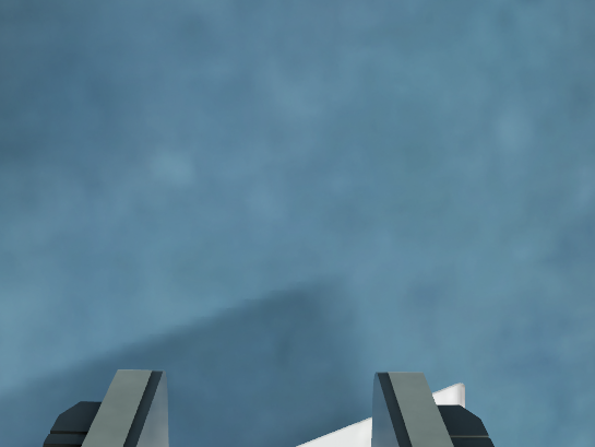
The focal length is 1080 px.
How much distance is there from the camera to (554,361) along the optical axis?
284 millimetres

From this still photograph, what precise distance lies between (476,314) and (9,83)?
128 millimetres

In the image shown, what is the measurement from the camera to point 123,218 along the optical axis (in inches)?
9.88

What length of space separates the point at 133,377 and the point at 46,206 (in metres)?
0.106

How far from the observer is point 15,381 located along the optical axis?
0.247 meters

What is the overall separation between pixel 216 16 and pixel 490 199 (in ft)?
0.272

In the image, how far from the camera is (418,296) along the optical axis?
0.894 feet

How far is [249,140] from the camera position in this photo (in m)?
0.258

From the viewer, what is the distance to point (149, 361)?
25.5 centimetres

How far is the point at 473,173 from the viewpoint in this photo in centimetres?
27.4

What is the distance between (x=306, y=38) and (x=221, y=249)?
5.4 centimetres

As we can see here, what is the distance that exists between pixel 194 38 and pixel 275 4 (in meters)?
0.021

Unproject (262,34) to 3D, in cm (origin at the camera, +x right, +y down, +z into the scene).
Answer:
(-0.8, -4.5, 25.7)

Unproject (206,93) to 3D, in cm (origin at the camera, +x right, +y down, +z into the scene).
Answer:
(-2.1, -3.1, 25.4)

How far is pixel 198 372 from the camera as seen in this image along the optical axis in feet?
0.848

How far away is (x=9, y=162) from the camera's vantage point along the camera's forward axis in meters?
0.243

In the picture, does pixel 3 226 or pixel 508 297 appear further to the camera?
pixel 508 297

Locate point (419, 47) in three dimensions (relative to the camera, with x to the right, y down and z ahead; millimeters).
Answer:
(30, -43, 268)

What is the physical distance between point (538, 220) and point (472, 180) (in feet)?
0.070
